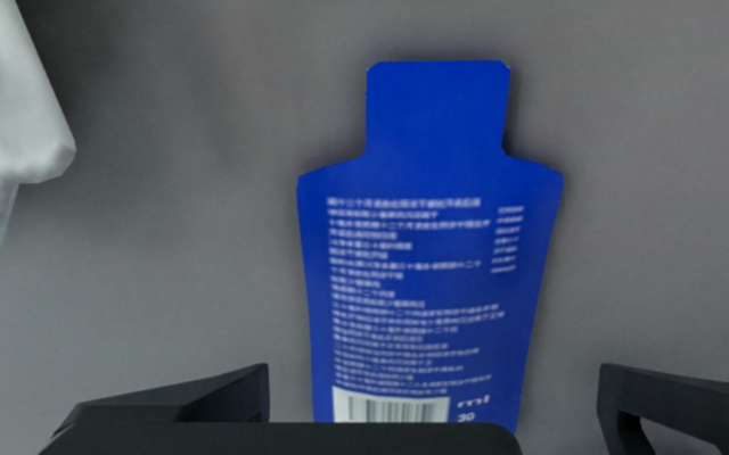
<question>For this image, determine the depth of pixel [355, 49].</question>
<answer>16.3 cm</answer>
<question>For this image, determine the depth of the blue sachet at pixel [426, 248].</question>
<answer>18.8 cm</answer>
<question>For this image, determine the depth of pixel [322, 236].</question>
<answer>18.9 cm</answer>
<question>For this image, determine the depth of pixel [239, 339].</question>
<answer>22.0 cm</answer>
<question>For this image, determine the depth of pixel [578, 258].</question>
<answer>20.1 cm</answer>
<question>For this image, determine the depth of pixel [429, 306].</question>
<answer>19.9 cm</answer>
